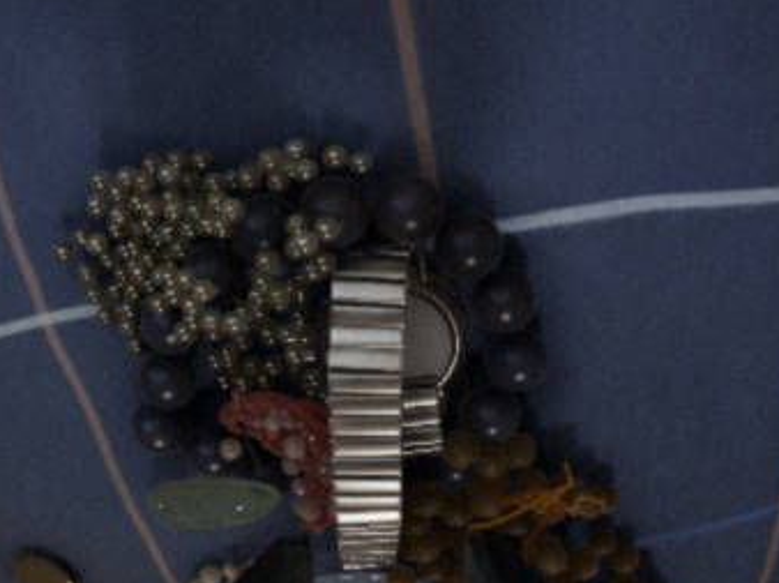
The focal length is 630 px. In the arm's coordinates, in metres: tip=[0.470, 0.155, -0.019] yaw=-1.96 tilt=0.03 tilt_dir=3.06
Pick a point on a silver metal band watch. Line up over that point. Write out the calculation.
Silver metal band watch: at (386, 390)
Going straight down, the gripper lands at: (386, 455)
Offset right in the picture ≈ 0.000 m
Offset up in the picture ≈ 0.013 m
Picture right, in the arm's axes = (cos(yaw), sin(yaw)) = (cos(-1.96), sin(-1.96)) = (-0.379, -0.925)
Picture up, in the arm's axes = (-sin(yaw), cos(yaw)) = (0.925, -0.379)
Move = offset right × picture right + offset up × picture up = 0.000 × (-0.379, -0.925) + 0.013 × (0.925, -0.379) = (0.012, -0.005) m
Target = tip + move = (0.470, 0.155) + (0.012, -0.005) = (0.482, 0.150) m
Distance to move = √(0.012² + (-0.005)²) = 0.013 m
Lined up to begin with (within 0.02 m)? 0.013 < 0.02, so yes
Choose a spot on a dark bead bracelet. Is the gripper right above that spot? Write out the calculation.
Dark bead bracelet: at (510, 296)
Going straight down, the gripper lands at: (386, 455)
Offset right in the picture ≈ 0.024 m
Offset up in the picture ≈ 0.028 m
Picture right, in the arm's axes = (cos(yaw), sin(yaw)) = (cos(-1.96), sin(-1.96)) = (-0.379, -0.925)
Picture up, in the arm's axes = (-sin(yaw), cos(yaw)) = (0.925, -0.379)
Move = offset right × picture right + offset up × picture up = 0.024 × (-0.379, -0.925) + 0.028 × (0.925, -0.379) = (0.017, -0.033) m
Target = tip + move = (0.470, 0.155) + (0.017, -0.033) = (0.487, 0.122) m
Distance to move = √(0.017² + (-0.033)²) = 0.037 m
Lined up (within 0.02 m)? 0.037 ≥ 0.02, so no
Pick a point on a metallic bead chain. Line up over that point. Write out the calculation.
Metallic bead chain: at (192, 215)
Going straight down, the gripper lands at: (386, 455)
Offset right in the picture ≈ -0.037 m
Offset up in the picture ≈ 0.044 m
Picture right, in the arm's axes = (cos(yaw), sin(yaw)) = (cos(-1.96), sin(-1.96)) = (-0.379, -0.925)
Picture up, in the arm's axes = (-sin(yaw), cos(yaw)) = (0.925, -0.379)
Move = offset right × picture right + offset up × picture up = -0.037 × (-0.379, -0.925) + 0.044 × (0.925, -0.379) = (0.055, 0.018) m
Target = tip + move = (0.470, 0.155) + (0.055, 0.018) = (0.525, 0.173) m
Distance to move = √(0.055² + 0.018²) = 0.058 m
Lined up to begin with (within 0.02 m)? 0.058 ≥ 0.02, so no
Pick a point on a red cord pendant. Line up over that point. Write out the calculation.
Red cord pendant: at (38, 581)
Going straight down, the gripper lands at: (386, 455)
Offset right in the picture ≈ -0.110 m
Offset up in the picture ≈ -0.067 m
Picture right, in the arm's axes = (cos(yaw), sin(yaw)) = (cos(-1.96), sin(-1.96)) = (-0.379, -0.925)
Picture up, in the arm's axes = (-sin(yaw), cos(yaw)) = (0.925, -0.379)
Move = offset right × picture right + offset up × picture up = -0.110 × (-0.379, -0.925) + (-0.067) × (0.925, -0.379) = (-0.020, 0.127) m
Target = tip + move = (0.470, 0.155) + (-0.020, 0.127) = (0.450, 0.282) m
Distance to move = √((-0.020)² + 0.127²) = 0.129 m
Lined up to begin with (within 0.02 m)? 0.129 ≥ 0.02, so no
